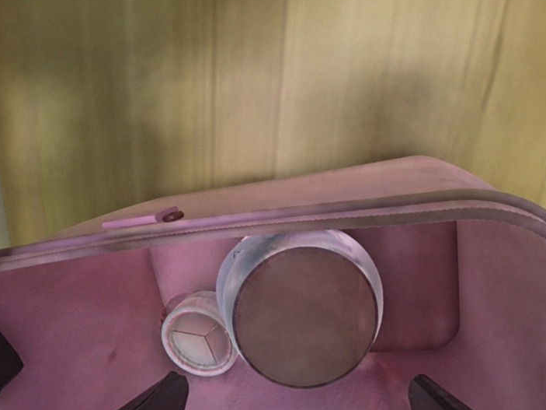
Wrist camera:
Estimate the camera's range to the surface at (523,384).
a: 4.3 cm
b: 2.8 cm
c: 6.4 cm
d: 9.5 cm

d

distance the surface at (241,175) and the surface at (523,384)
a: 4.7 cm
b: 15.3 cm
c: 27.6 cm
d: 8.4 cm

b

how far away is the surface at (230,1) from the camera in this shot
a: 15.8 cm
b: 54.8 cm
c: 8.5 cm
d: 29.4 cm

a

